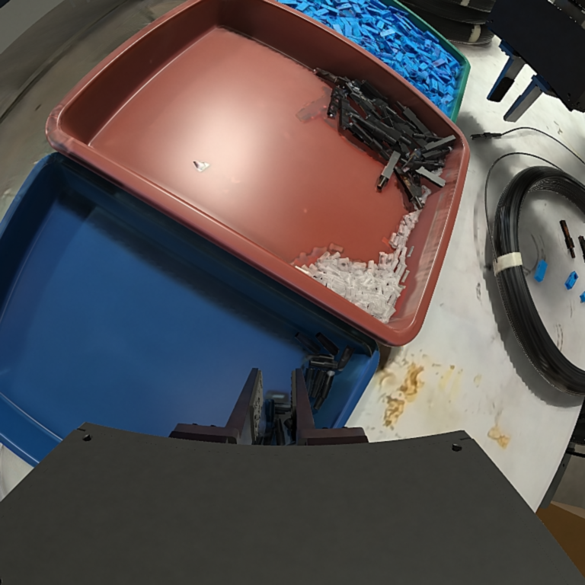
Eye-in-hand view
Looking at the black cable coil seen at (509, 280) and the green tray seen at (453, 116), the camera sits closer to the black cable coil.
Looking at pixel (230, 456) and the black connector seen at (369, 119), the camera sits closer to pixel (230, 456).
Looking at pixel (417, 548) and the red tray seen at (322, 199), the camera sits closer to pixel (417, 548).
Looking at pixel (385, 95) and pixel (202, 273), the camera sits closer to pixel (202, 273).
